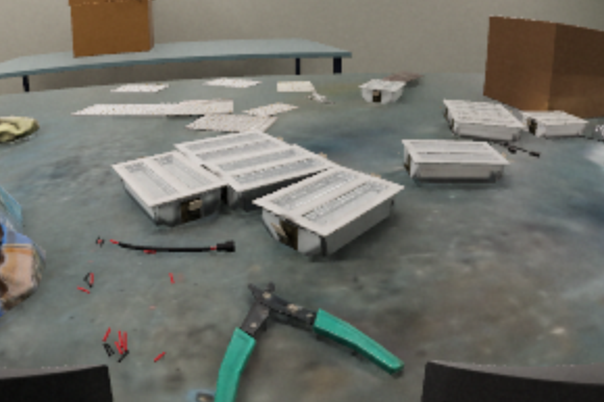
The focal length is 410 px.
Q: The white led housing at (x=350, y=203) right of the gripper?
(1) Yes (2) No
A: (1) Yes
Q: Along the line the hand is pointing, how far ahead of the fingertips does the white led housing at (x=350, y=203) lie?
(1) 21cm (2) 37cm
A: (2) 37cm
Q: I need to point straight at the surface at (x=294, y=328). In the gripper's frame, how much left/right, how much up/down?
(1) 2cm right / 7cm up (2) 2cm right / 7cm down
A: (2) 2cm right / 7cm down
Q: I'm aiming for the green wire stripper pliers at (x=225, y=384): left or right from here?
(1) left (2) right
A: (1) left
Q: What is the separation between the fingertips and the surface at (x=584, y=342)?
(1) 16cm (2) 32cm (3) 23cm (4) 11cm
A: (2) 32cm
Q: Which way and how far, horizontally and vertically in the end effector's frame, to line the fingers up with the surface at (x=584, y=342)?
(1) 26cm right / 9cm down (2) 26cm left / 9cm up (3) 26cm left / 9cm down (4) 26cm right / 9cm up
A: (1) 26cm right / 9cm down
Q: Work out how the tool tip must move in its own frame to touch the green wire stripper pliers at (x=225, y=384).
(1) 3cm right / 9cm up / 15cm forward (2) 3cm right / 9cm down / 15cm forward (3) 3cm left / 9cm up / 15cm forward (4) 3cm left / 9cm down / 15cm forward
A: (4) 3cm left / 9cm down / 15cm forward
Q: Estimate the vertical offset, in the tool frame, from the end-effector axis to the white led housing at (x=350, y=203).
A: 2cm up
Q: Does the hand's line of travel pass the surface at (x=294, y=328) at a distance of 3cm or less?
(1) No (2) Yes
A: (1) No
